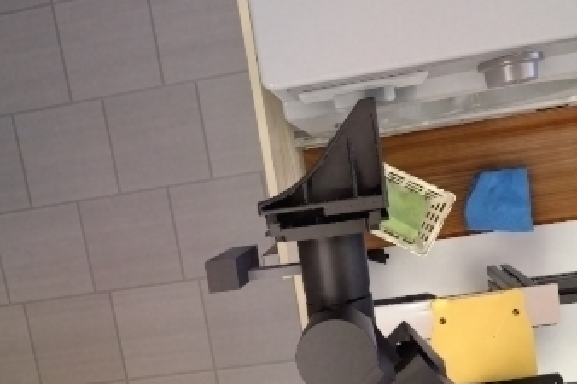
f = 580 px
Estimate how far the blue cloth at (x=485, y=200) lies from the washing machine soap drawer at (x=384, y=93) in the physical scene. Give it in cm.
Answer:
about 47.1 centimetres
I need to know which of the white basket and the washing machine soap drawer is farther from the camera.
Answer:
the white basket
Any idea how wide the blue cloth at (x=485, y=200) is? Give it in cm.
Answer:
about 9.4 centimetres
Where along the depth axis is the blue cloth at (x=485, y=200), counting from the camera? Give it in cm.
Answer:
about 88.6 centimetres
